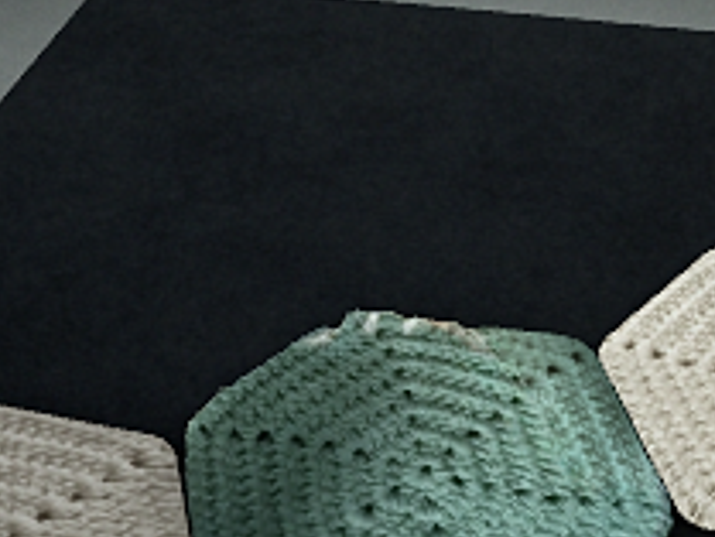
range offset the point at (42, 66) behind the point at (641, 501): 22.0 cm.
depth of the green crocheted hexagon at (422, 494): 38.8 cm.
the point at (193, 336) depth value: 45.7 cm.
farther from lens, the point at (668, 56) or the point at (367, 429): The point at (668, 56).
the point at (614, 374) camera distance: 42.5 cm.
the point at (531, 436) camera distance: 40.4 cm.
